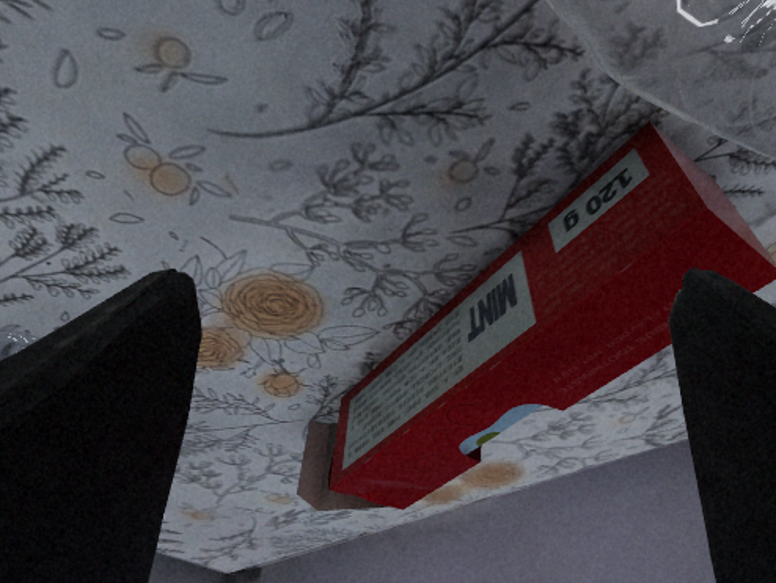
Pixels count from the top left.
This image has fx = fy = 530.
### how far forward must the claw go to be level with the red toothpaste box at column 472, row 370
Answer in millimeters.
80 millimeters

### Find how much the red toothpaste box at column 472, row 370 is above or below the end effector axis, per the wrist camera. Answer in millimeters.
down 54 millimeters

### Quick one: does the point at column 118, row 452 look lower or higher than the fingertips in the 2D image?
lower

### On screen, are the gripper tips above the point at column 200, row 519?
yes

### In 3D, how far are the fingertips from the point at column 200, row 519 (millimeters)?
346 millimeters

